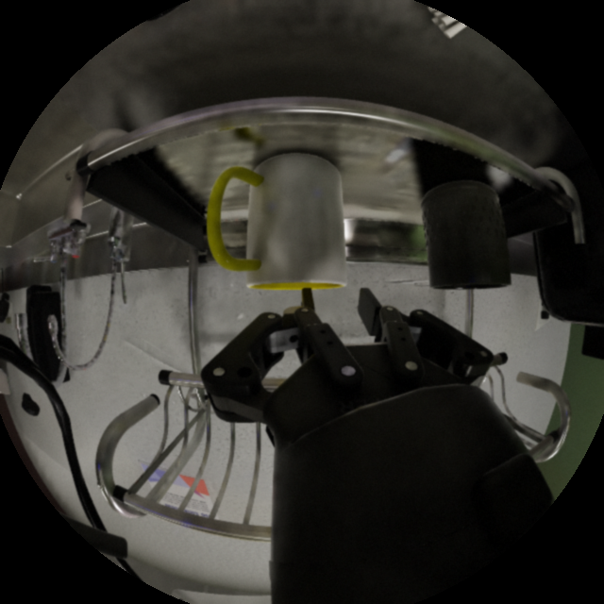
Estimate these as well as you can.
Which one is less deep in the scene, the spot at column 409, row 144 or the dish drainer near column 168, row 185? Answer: spot at column 409, row 144
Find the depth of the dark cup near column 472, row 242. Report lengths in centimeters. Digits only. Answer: 15.1
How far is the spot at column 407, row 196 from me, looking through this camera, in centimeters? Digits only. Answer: 20.9
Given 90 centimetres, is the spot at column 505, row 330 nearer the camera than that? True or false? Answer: True.
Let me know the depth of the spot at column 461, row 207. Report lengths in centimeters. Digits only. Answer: 15.4
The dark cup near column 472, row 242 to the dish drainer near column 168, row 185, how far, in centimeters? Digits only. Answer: 28.8
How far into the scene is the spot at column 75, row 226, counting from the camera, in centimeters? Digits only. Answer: 8.8
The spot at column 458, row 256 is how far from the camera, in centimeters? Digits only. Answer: 16.2
